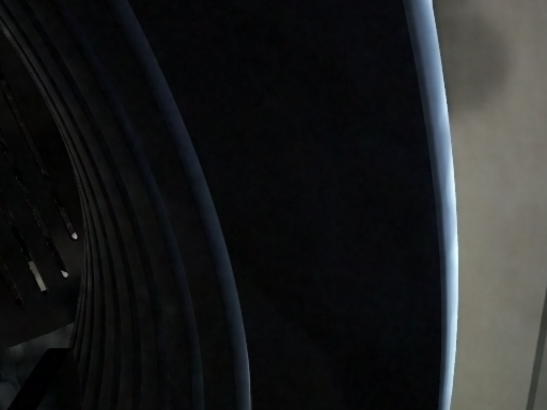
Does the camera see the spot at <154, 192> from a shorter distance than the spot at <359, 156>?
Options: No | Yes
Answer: No
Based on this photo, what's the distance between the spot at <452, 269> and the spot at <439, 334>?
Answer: 0.012m.
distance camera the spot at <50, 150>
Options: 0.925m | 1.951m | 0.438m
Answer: 0.438m
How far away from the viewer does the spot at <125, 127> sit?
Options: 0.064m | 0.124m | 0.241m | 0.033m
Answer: 0.124m
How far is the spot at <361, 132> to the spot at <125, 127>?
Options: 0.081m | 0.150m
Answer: 0.081m
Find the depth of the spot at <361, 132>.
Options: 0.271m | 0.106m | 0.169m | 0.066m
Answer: 0.066m
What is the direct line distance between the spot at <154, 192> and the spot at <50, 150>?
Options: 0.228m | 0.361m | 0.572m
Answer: 0.361m
